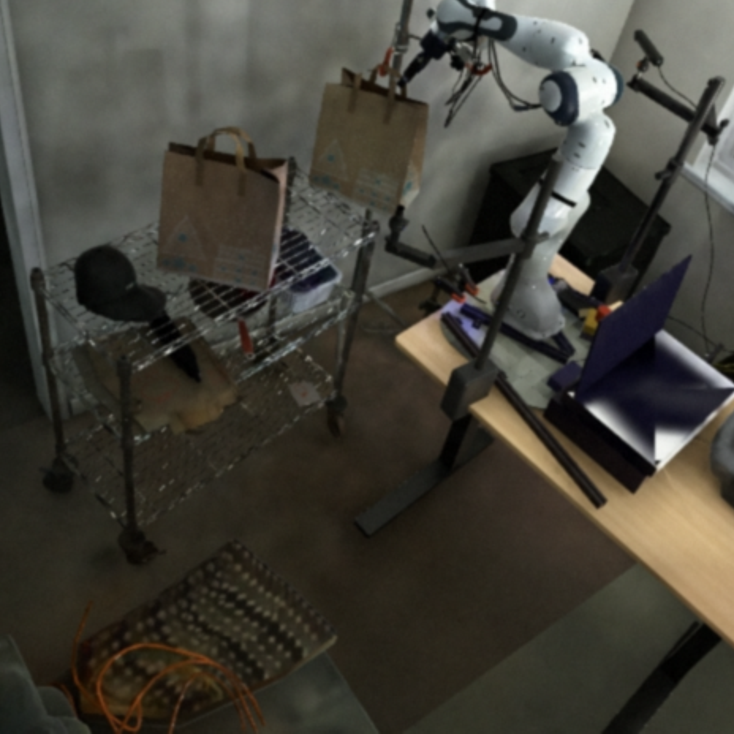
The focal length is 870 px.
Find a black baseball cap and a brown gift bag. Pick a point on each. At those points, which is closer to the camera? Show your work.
Black baseball cap: at (105, 274), depth ≈ 211.4 cm
Brown gift bag: at (386, 127), depth ≈ 250.9 cm
Depths: 211.4 < 250.9
Closer to the camera: black baseball cap
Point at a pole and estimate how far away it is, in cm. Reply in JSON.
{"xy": [404, 35], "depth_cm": 263.9}
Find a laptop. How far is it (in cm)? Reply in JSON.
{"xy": [631, 393], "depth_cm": 219.7}
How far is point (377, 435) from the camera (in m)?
3.345
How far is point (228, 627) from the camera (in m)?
2.111
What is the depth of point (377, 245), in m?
3.607
